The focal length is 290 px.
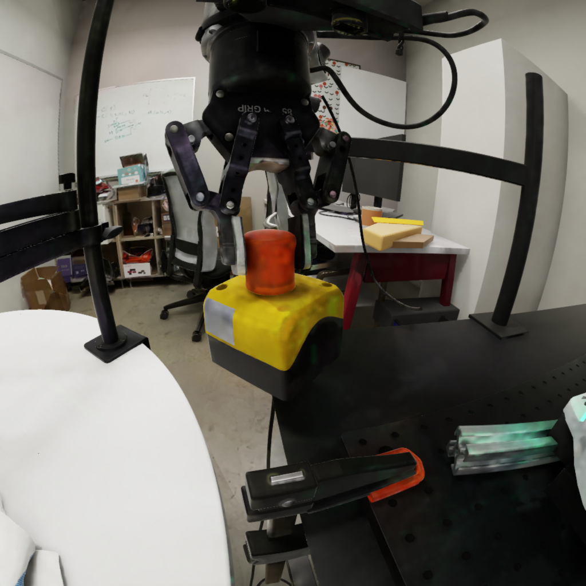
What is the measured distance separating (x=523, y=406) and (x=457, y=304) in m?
1.283

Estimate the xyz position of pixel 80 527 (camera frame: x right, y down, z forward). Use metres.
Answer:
(-0.181, 0.200, 0.139)

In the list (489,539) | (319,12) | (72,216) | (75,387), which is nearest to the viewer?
(489,539)

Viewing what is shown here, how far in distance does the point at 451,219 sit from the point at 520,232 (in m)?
1.155

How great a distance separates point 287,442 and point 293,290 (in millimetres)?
107

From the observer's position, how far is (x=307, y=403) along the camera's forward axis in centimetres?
22.4

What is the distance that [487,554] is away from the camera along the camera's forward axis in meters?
0.083

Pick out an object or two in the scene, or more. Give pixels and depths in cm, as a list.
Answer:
- black rod stand (88, 159): 27.8 cm
- emergency stop box (289, 333): 16.3 cm

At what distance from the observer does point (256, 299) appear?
0.606ft

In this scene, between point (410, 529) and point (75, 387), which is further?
point (75, 387)

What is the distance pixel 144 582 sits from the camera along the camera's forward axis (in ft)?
0.376

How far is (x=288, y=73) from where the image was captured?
0.144m

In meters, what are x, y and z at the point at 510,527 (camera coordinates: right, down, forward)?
(0.128, 0.138, 0.095)

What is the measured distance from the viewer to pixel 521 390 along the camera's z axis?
211 mm

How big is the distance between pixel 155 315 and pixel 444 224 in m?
1.949

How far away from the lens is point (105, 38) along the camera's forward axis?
21.7 centimetres

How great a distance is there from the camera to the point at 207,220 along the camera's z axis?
4.952ft

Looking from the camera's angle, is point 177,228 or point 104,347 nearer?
point 104,347
